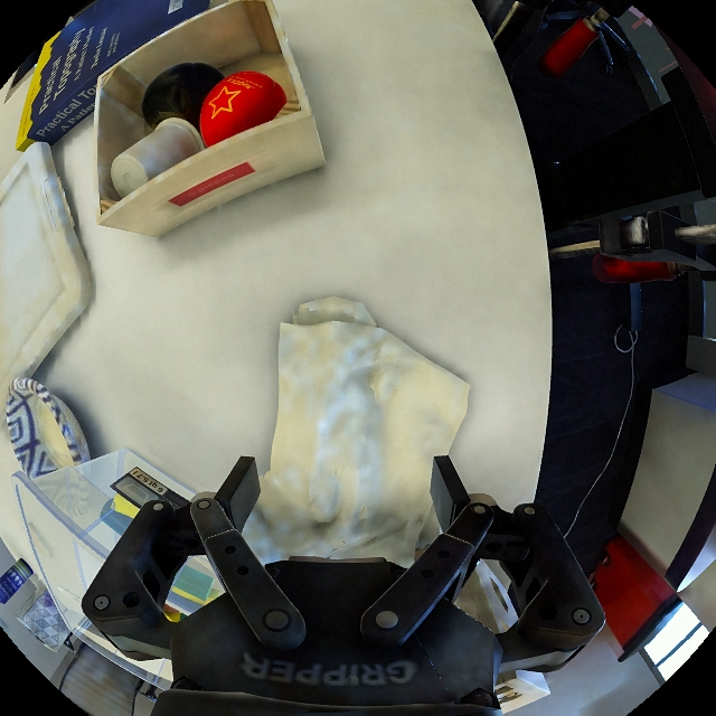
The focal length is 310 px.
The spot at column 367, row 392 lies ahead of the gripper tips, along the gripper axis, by 45 millimeters.
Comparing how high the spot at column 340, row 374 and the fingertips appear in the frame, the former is higher.
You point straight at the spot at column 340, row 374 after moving 3 millimeters to the left and 42 millimeters up.
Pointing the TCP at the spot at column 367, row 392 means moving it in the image up.
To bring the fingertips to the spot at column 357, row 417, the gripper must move 6 millimeters to the right, 14 millimeters up and 33 millimeters forward.
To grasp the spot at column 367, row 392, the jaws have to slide right.
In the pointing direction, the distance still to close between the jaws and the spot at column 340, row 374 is 28 millimeters.
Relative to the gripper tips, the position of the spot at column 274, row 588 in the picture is lower.
